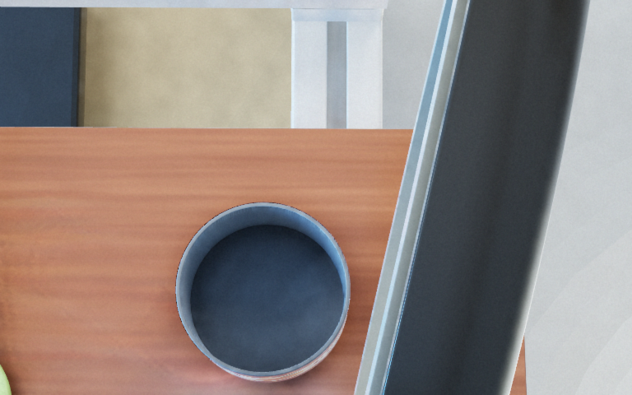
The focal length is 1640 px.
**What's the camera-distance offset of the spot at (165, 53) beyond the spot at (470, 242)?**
The spot at (165, 53) is 98.0 cm farther back.

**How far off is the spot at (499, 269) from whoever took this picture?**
It's about 30.8 cm away.

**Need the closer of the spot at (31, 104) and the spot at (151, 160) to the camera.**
The spot at (151, 160) is closest.

